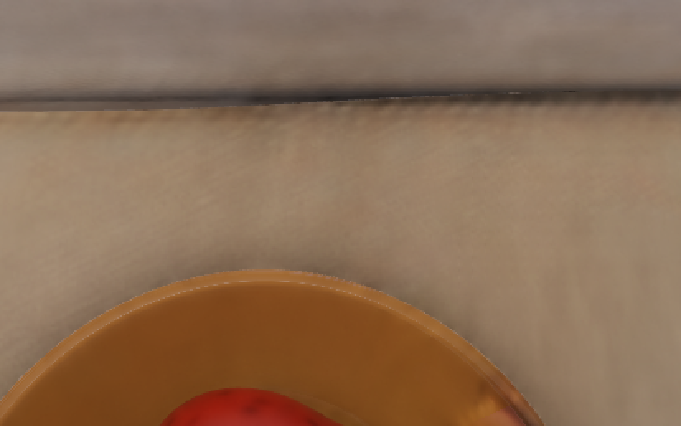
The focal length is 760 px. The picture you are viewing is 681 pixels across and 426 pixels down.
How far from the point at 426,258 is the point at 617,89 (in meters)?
0.046

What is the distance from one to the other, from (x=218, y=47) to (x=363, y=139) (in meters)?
0.032

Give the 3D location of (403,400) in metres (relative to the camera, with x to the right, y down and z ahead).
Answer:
(0.008, 0.026, 0.108)

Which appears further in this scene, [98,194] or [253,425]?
[98,194]

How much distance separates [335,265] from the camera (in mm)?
125

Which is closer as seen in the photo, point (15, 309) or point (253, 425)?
point (253, 425)

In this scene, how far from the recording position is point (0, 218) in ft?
0.403

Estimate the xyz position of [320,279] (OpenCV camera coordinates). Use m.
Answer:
(-0.003, 0.008, 0.097)

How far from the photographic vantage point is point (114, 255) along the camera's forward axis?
0.123 m

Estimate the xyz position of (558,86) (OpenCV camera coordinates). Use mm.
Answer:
(37, -22, 134)

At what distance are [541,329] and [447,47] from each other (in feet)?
0.155

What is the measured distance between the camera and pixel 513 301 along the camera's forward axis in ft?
0.415

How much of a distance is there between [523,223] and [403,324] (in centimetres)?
4.1

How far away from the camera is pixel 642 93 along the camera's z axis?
136 mm

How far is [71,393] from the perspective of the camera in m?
0.096

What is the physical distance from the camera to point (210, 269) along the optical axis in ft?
0.405

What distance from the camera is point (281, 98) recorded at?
5.31 inches

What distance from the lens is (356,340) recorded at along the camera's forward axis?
0.103 meters
